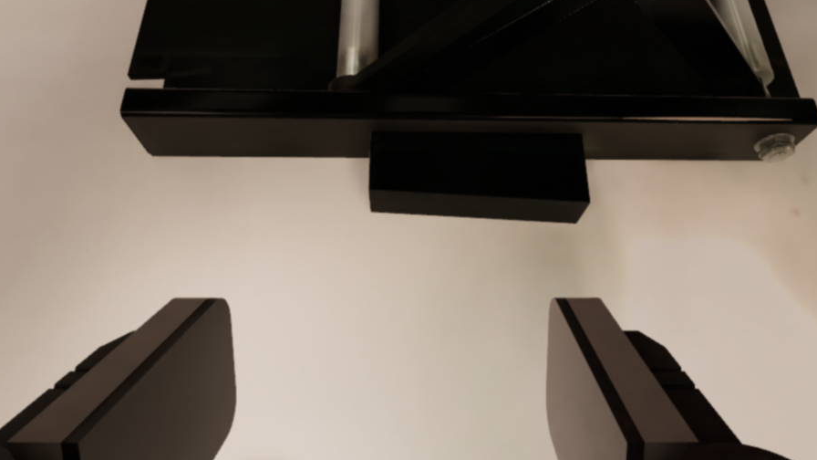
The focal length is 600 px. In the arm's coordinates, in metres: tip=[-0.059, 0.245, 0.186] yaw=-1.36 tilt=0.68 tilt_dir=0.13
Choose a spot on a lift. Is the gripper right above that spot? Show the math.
Lift: at (494, 8)
Spot straight below the gripper: (394, 450)
Offset right in the image: about 0.039 m
Offset up in the image: about 0.178 m
Image right, in the arm's axes = (cos(yaw), sin(yaw)) = (cos(-1.36), sin(-1.36)) = (0.209, -0.978)
Image up, in the arm's axes = (-sin(yaw), cos(yaw)) = (0.978, 0.209)
Move = offset right * image right + offset up * image up = 0.039 * (0.209, -0.978) + 0.178 * (0.978, 0.209) = (0.182, -0.001) m
Goal = tip + move = (-0.059, 0.245) + (0.182, -0.001) = (0.123, 0.244) m
Distance to move = sqrt(0.182^2 + (-0.001)^2) = 0.182 m
Lined up (within 0.02 m)? 0.182 >= 0.02, so no
